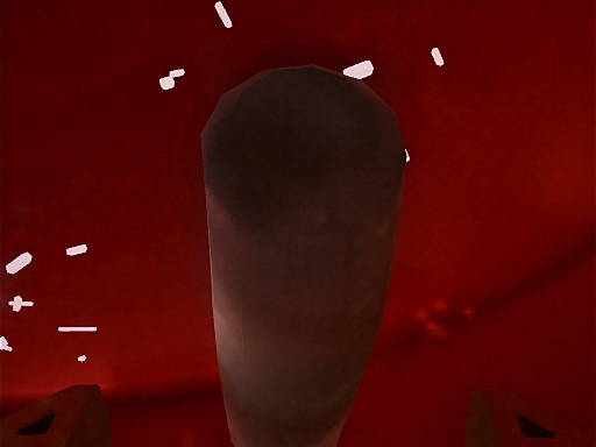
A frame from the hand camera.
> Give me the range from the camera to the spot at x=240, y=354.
Maybe 10.0 cm.
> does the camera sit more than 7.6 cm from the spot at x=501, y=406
Yes.
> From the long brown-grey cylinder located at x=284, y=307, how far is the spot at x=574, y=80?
4.9 cm
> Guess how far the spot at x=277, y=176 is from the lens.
6.6 cm.
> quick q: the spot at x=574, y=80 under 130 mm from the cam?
Yes.
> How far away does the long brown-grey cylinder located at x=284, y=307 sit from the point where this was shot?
It's about 8.0 cm away.
